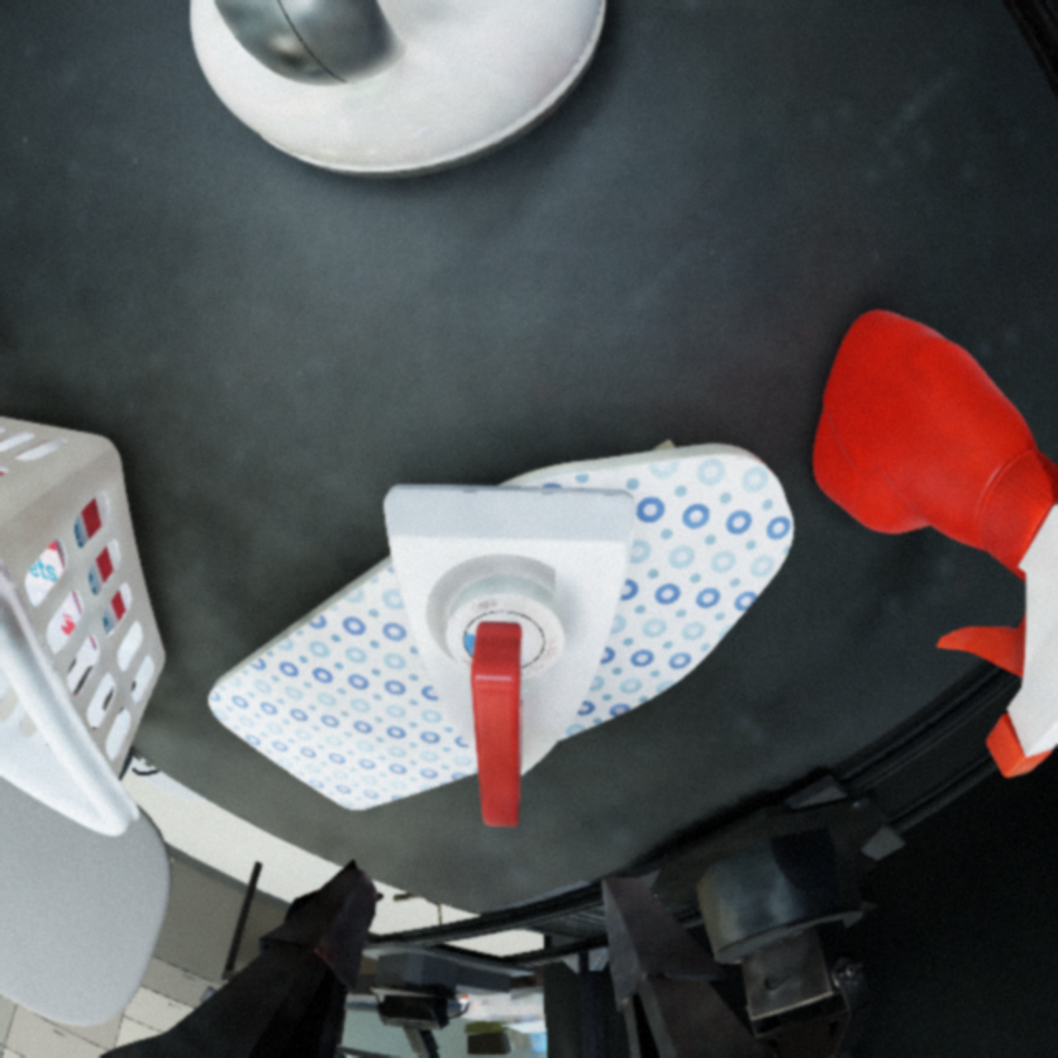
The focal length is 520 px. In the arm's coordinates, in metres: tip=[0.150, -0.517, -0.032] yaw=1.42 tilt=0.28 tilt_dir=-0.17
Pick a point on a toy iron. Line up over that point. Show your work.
Toy iron: at (534, 567)
Going straight down, the gripper lands at: (494, 783)
Offset right in the image ≈ 0.010 m
Offset up in the image ≈ 0.032 m
Image right, in the arm's axes = (cos(yaw), sin(yaw)) = (cos(1.42), sin(1.42)) = (0.150, 0.989)
Image up, in the arm's axes = (-sin(yaw), cos(yaw)) = (-0.989, 0.150)
Move = offset right × image right + offset up × image up = 0.010 × (0.150, 0.989) + 0.032 × (-0.989, 0.150) = (-0.030, 0.015) m
Target = tip + move = (0.150, -0.517) + (-0.030, 0.015) = (0.120, -0.502) m
Length of the move = √((-0.030)² + 0.015²) = 0.034 m
Already lined up (within 0.02 m)? 0.034 ≥ 0.02, so no
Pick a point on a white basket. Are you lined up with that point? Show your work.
White basket: at (88, 791)
Going straight down, the gripper lands at: (494, 783)
Offset right in the image ≈ -0.174 m
Offset up in the image ≈ -0.049 m
Image right, in the arm's axes = (cos(yaw), sin(yaw)) = (cos(1.42), sin(1.42)) = (0.150, 0.989)
Image up, in the arm's axes = (-sin(yaw), cos(yaw)) = (-0.989, 0.150)
Move = offset right × image right + offset up × image up = -0.174 × (0.150, 0.989) + (-0.049) × (-0.989, 0.150) = (0.022, -0.179) m
Target = tip + move = (0.150, -0.517) + (0.022, -0.179) = (0.172, -0.696) m
Length of the move = √(0.022² + (-0.179)²) = 0.180 m
Lined up (within 0.02 m)? 0.180 ≥ 0.02, so no
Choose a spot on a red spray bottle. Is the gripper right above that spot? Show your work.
Red spray bottle: at (915, 447)
Going straight down, the gripper lands at: (494, 783)
Offset right in the image ≈ 0.122 m
Offset up in the image ≈ 0.073 m
Image right, in the arm's axes = (cos(yaw), sin(yaw)) = (cos(1.42), sin(1.42)) = (0.150, 0.989)
Image up, in the arm's axes = (-sin(yaw), cos(yaw)) = (-0.989, 0.150)
Move = offset right × image right + offset up × image up = 0.122 × (0.150, 0.989) + 0.073 × (-0.989, 0.150) = (-0.054, 0.132) m
Target = tip + move = (0.150, -0.517) + (-0.054, 0.132) = (0.096, -0.385) m
Length of the move = √((-0.054)² + 0.132²) = 0.143 m
Lined up (within 0.02 m)? 0.143 ≥ 0.02, so no
